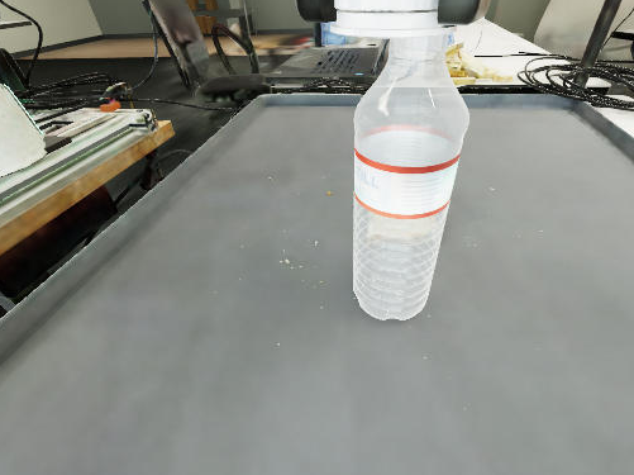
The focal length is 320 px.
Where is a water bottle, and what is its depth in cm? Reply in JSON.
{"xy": [410, 155], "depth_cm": 15.7}
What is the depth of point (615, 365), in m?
0.214
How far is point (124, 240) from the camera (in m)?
0.340
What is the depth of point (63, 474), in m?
0.179
